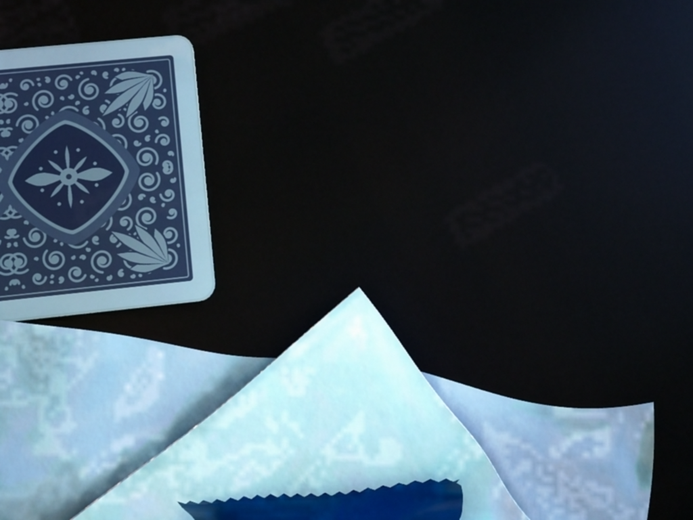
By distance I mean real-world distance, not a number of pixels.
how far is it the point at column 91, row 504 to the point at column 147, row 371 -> I'd say 30 mm.
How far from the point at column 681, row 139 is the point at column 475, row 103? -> About 51 mm, straight-line.
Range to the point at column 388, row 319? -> It's roughly 170 mm from the lens.
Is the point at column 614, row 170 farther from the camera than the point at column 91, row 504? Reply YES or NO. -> YES
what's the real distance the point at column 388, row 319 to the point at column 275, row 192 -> Just about 40 mm.
